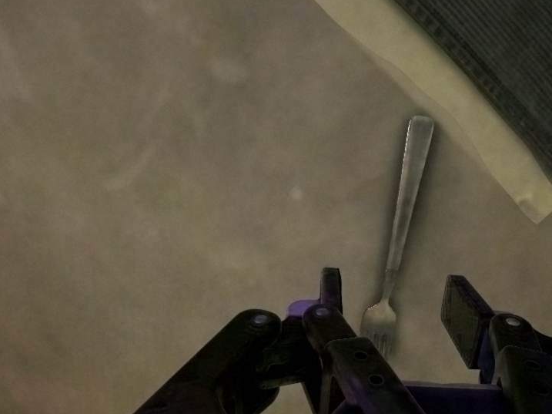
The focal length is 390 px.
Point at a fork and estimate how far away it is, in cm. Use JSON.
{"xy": [376, 317], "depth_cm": 29.0}
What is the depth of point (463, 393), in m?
0.092
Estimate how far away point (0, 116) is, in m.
0.246
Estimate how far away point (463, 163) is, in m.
0.256
